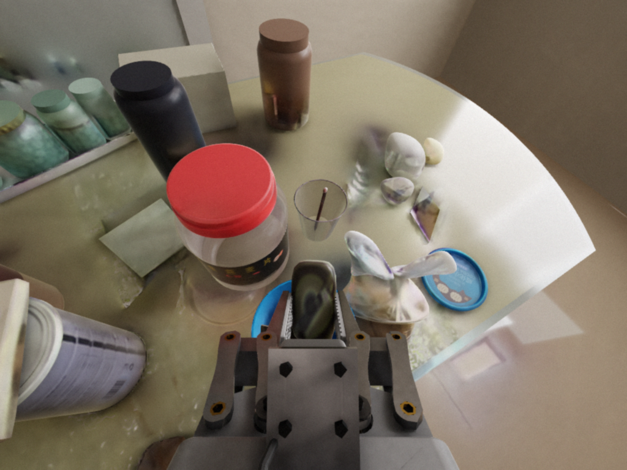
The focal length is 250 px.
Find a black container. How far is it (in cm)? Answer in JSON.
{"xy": [171, 130], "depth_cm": 36.0}
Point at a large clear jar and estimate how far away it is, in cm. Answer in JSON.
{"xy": [201, 185], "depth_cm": 27.7}
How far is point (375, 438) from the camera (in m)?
0.086
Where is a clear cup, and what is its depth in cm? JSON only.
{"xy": [327, 206], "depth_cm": 48.1}
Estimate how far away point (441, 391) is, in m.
1.048
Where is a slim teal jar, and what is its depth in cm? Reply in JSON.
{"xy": [55, 104], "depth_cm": 45.5}
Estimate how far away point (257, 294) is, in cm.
42.2
